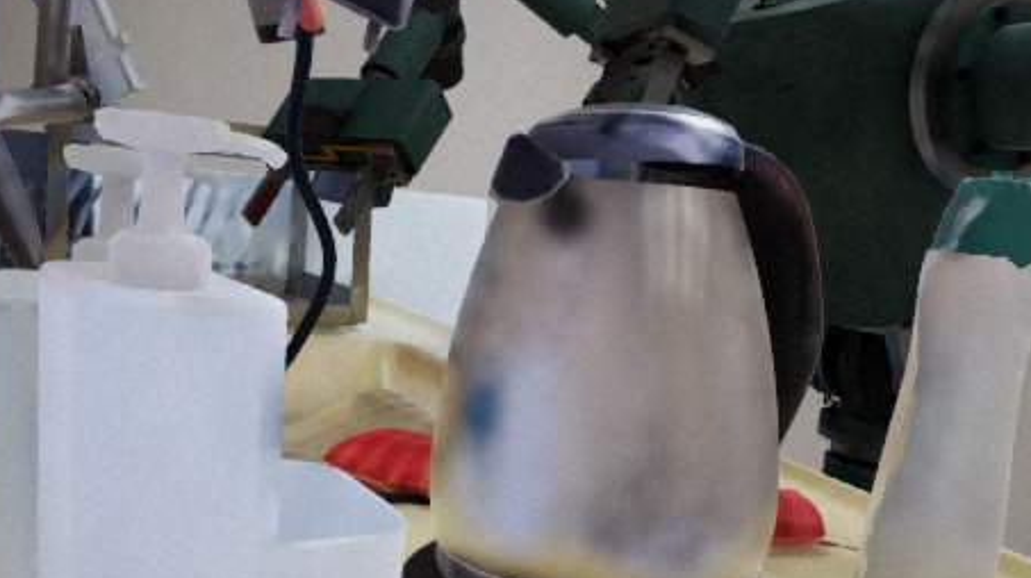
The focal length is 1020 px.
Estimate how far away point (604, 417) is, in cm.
38.5
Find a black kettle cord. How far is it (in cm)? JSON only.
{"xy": [301, 64], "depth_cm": 38.5}
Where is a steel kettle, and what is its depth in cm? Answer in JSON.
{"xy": [620, 258], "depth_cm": 38.9}
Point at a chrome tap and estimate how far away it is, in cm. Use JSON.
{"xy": [44, 105], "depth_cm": 67.9}
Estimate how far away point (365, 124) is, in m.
0.869
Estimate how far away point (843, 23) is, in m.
0.808
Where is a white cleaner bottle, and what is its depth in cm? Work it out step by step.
Pixel: (957, 513)
Edge pixels: (903, 381), (1016, 405)
Size in the image = √((1016 - 903)² + (405 - 381)²) = 116 px
True size ≈ 5.3 cm
Distance from the camera = focal length × true size / size in the image = 1020 × 5.3 / 116 = 46.6 cm
